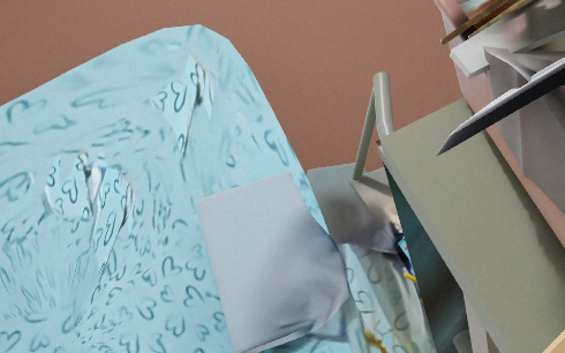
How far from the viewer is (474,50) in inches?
20.85

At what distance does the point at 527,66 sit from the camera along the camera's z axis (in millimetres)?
489

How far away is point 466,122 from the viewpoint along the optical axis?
456 mm

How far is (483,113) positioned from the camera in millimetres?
444

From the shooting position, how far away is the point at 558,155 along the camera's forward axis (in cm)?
45.9
